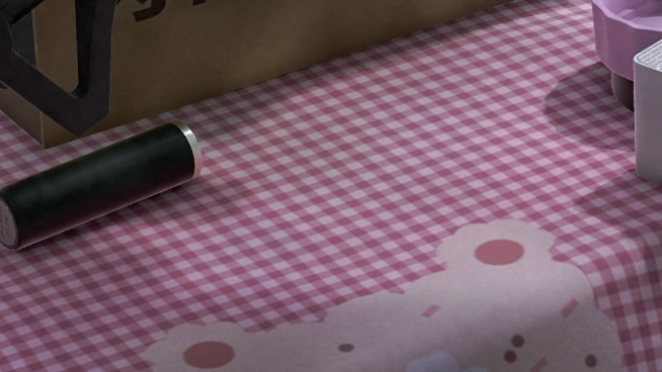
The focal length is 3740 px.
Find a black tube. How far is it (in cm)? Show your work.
Pixel: (173, 140)
Edge pixels: (155, 127), (179, 184)
Apparent span = √((179 − 155)² + (184 − 127)²) = 62 px
Physical span ≈ 2.1 cm
Distance from the camera = focal length × physical span / apparent span = 3740 × 2.1 / 62 = 126.7 cm
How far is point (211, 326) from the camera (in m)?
1.186
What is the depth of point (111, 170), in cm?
124.7
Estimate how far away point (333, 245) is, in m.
1.227
